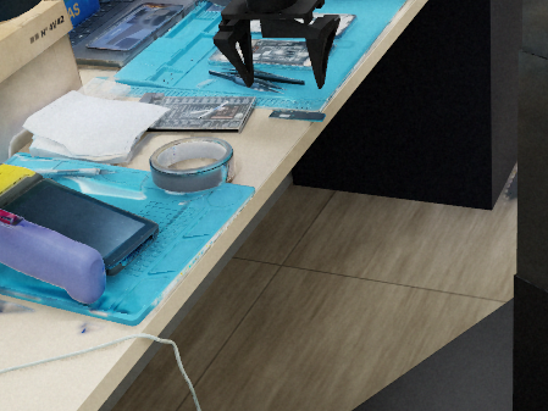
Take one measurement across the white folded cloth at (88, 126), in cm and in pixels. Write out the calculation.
True span ≈ 14.6 cm
Endpoints: (25, 120), (142, 132)
Apparent span = √((142 − 25)² + (132 − 120)²) = 118 px
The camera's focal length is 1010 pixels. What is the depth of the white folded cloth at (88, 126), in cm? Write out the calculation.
Distance = focal length × true span ÷ apparent span = 1010 × 14.6 ÷ 118 = 125.0 cm
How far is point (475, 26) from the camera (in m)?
2.090
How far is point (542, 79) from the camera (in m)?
0.999
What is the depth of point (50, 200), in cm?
103.6
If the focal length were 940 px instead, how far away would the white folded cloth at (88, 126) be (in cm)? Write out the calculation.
Distance = focal length × true span ÷ apparent span = 940 × 14.6 ÷ 118 = 116.3 cm
